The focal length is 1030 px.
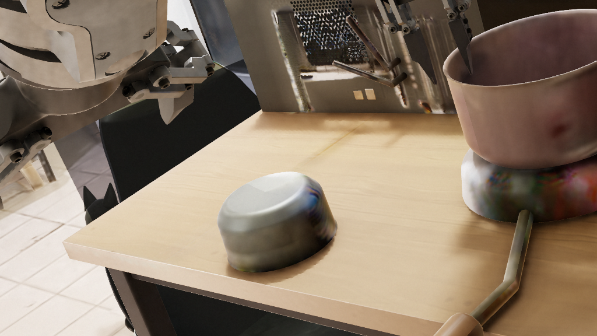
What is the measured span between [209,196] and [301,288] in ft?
1.026

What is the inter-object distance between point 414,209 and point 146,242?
33.1 centimetres

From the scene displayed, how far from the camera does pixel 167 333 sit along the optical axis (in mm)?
1335

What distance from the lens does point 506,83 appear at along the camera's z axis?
3.559 ft

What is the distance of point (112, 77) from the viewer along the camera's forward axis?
397 mm

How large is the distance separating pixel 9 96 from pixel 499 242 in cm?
59.6

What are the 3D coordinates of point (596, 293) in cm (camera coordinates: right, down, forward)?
(24.2, 10.2, 83.2)

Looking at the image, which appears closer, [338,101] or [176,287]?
[176,287]

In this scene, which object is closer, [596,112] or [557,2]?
[596,112]

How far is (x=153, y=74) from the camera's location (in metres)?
0.486

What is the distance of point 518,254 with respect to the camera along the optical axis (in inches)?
35.22

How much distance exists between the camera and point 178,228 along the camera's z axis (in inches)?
47.67

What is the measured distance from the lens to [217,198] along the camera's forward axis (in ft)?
4.127

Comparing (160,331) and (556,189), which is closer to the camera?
(556,189)

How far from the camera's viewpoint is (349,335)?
4.852 ft

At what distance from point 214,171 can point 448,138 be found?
319mm

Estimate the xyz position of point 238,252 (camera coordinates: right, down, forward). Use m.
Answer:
(-0.062, 0.087, 1.050)

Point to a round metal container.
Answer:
(260, 210)
